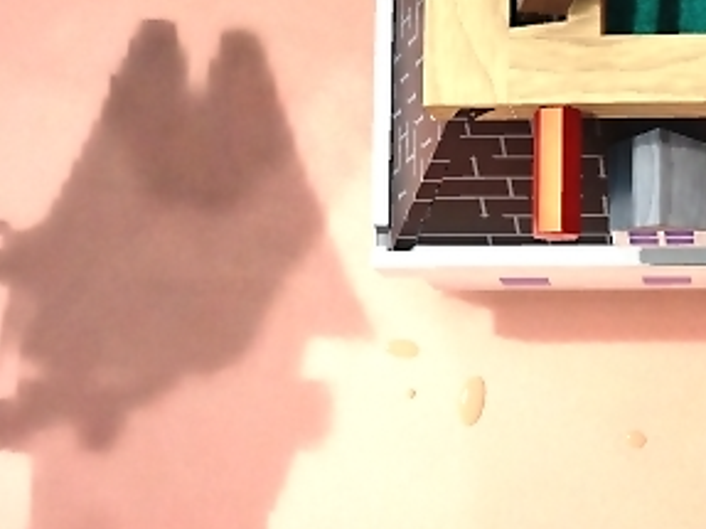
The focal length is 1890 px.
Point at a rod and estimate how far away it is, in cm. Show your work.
Pixel: (562, 178)
Edges: (557, 105), (557, 241)
Size in the image = 241 - 105 = 136 px
Actual size ≈ 2.7 cm
Distance from the camera = focal length · actual size / size in the image = 1890 · 2.7 / 136 = 37.5 cm
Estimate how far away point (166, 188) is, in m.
0.534
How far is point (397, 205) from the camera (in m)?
0.448
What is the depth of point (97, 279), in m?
0.531
